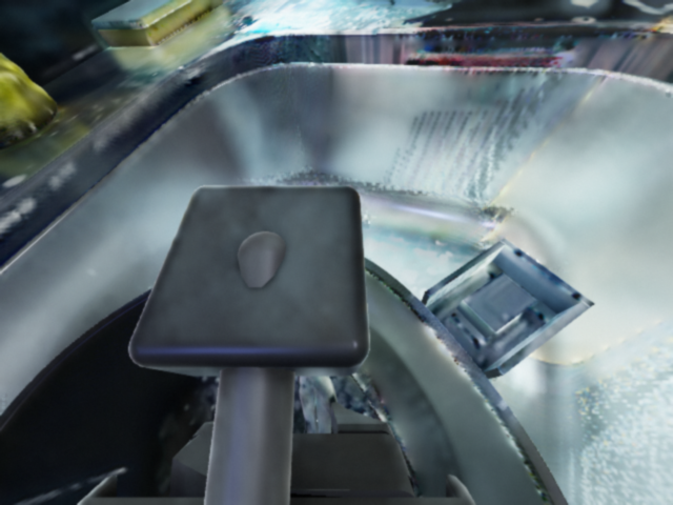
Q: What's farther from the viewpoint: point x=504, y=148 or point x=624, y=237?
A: Point x=504, y=148.
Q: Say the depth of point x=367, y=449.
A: Approximately 7.5 cm.
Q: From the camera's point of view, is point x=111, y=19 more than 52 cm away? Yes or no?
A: No.
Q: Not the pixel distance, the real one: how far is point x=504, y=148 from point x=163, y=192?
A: Approximately 26.4 cm.
